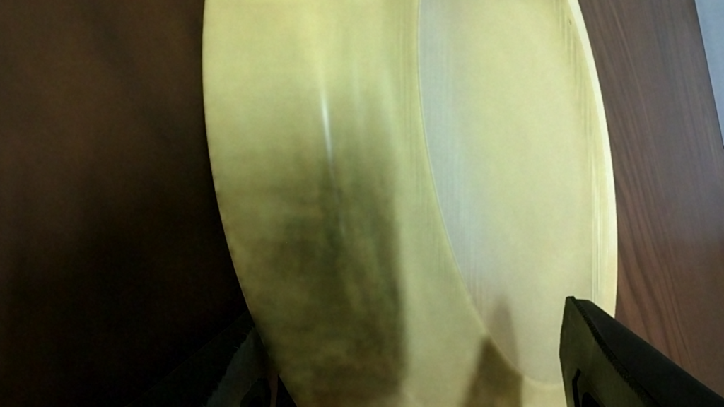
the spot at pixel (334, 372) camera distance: 9.0 centimeters
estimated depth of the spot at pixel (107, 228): 8.9 centimeters
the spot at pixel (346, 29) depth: 8.5 centimeters
